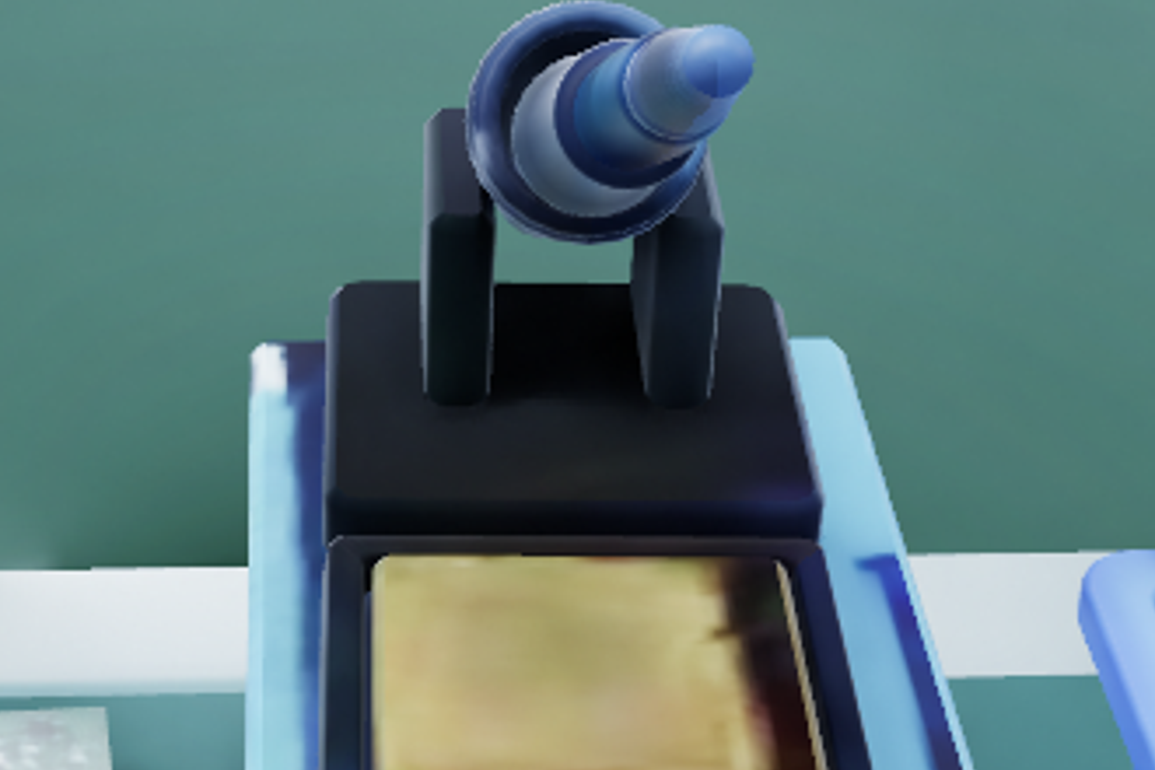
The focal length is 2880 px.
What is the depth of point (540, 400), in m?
0.480
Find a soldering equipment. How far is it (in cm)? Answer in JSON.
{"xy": [530, 740], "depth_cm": 41.1}
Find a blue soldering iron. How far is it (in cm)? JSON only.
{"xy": [600, 99], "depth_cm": 34.4}
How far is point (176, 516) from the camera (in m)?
0.651
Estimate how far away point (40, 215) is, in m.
0.764
